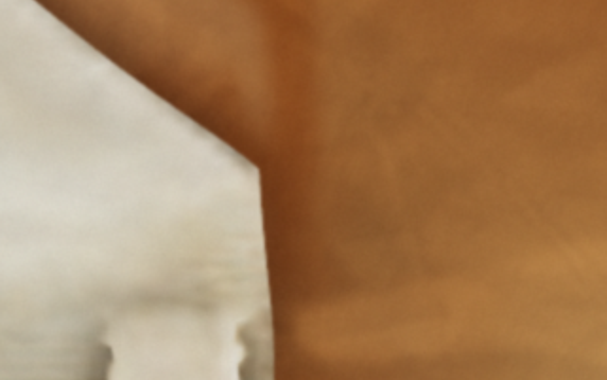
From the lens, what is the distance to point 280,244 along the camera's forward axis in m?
0.126

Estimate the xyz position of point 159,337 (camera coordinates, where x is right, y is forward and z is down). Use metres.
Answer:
(-0.010, 0.113, 0.010)

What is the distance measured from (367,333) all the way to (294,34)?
1.58 inches

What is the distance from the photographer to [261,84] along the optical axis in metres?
0.109

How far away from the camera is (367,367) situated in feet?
0.471

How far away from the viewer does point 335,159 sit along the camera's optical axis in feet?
0.383

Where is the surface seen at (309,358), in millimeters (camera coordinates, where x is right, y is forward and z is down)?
(0, 142, 14)

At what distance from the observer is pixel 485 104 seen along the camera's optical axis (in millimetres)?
111

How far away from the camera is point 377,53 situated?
107 millimetres

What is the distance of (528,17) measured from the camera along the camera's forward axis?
0.104 metres

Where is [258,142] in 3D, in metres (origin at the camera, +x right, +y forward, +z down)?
(-0.003, 0.115, -0.003)

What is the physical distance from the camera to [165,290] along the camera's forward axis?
112mm

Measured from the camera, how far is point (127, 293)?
113 mm
